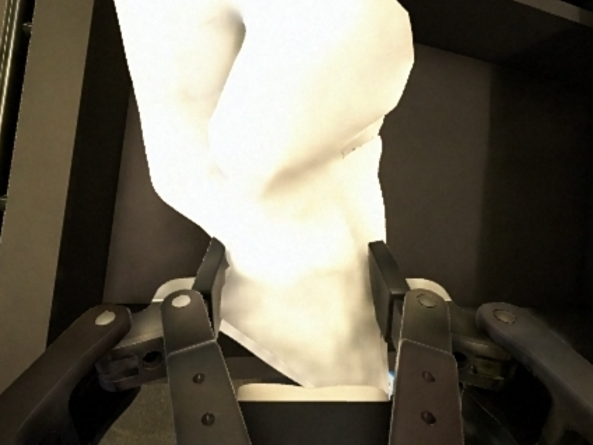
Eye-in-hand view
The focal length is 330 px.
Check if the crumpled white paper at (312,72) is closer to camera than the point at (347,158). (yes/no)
Yes.

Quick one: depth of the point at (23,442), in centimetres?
Around 6.5 cm.

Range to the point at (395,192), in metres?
Estimated at 0.311 m.

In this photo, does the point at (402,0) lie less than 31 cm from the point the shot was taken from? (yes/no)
Yes.

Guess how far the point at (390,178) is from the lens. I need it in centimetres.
Estimated at 30.8 cm.

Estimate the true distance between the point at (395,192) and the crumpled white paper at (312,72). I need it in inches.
About 10.1 in apart.

